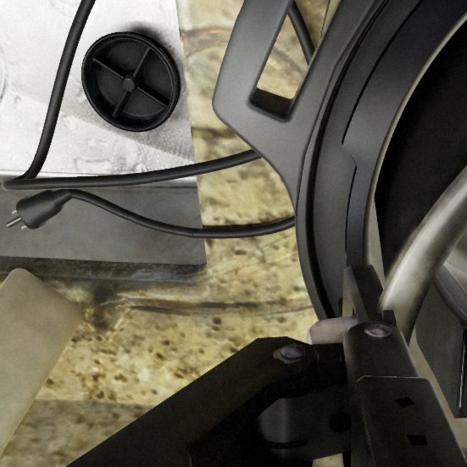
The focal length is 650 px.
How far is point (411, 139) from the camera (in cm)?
17.6
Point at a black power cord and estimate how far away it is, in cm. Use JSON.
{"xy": [31, 214], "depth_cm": 45.0}
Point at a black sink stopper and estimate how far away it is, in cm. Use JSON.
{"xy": [142, 75], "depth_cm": 53.9}
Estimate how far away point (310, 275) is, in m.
0.21
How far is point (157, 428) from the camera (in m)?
0.10
